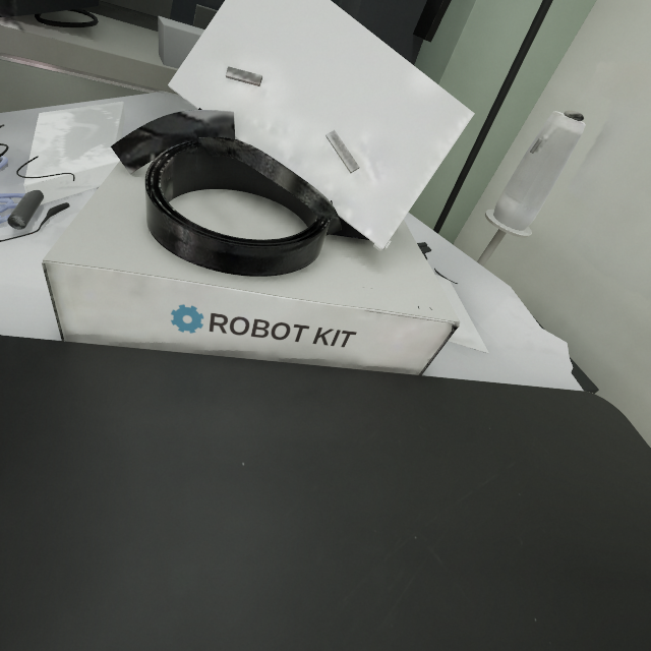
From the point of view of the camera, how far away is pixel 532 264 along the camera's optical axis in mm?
1581

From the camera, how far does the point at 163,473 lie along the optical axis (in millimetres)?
308

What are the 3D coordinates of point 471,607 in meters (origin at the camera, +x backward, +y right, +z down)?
(-0.300, 0.119, 0.230)

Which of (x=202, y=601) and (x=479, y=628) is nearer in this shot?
(x=202, y=601)

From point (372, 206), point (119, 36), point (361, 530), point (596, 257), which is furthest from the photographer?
point (596, 257)

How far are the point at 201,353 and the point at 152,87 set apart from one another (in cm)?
104.3

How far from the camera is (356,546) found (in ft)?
1.01

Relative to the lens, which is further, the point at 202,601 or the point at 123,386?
the point at 123,386

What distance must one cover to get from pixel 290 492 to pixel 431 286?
300 millimetres

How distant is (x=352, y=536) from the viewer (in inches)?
12.35

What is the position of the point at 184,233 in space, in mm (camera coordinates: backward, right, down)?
(-354, -135, -88)

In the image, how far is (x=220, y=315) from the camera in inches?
15.28

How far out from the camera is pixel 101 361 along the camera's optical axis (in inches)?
14.39

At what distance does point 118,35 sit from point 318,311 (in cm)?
134.3

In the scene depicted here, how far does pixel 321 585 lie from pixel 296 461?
0.10 metres

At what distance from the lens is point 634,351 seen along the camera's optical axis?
122.8 centimetres

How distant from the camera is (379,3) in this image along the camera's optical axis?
1058 millimetres
